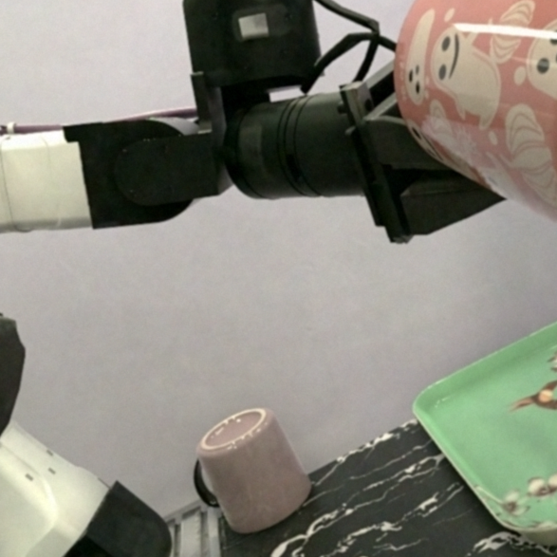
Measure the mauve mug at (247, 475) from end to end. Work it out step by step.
Physical size ≈ 11.3 cm
Endpoints: (220, 423), (274, 525)
Size in pixels = sqrt((274 - 220)^2 + (525 - 423)^2) = 115 px
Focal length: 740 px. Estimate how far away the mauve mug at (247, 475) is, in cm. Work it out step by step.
Depth = focal length * physical size / size in pixels = 740 * 11.3 / 115 = 72.7 cm
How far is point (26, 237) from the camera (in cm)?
75.8
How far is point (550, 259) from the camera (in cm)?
84.9
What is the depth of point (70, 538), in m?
0.444
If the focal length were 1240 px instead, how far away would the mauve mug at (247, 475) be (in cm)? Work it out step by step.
Depth = focal length * physical size / size in pixels = 1240 * 11.3 / 115 = 121.8 cm
